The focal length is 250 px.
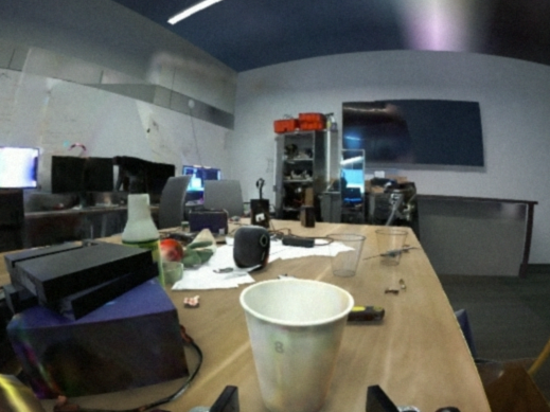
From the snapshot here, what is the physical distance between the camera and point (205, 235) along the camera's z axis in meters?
0.81

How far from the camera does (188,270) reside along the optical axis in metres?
0.58

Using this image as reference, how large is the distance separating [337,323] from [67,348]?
0.758 ft

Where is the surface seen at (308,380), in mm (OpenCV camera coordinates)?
(22, 128, 155)

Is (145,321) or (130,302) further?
(130,302)

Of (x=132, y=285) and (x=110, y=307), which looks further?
(x=132, y=285)

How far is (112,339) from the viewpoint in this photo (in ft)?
0.57

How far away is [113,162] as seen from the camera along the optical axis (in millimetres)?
338

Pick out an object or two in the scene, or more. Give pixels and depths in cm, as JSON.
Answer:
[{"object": "white sheet", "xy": [203, 278], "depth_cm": 53.5}, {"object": "clear plastic cup", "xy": [342, 245], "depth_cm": 53.7}, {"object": "white cup", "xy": [282, 308], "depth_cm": 22.6}, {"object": "black box", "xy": [53, 275], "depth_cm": 15.6}]

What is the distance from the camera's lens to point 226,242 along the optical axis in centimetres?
93.9

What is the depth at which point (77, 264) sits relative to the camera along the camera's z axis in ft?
0.65

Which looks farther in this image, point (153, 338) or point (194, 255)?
point (194, 255)

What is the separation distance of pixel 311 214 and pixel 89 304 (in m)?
1.30

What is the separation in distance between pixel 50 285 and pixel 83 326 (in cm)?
4.5

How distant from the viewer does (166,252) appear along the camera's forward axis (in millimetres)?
566

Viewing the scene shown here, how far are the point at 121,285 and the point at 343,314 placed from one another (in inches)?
8.79

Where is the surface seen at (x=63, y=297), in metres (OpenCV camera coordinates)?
(-0.187, 0.076, 0.158)

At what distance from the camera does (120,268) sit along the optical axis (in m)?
0.23
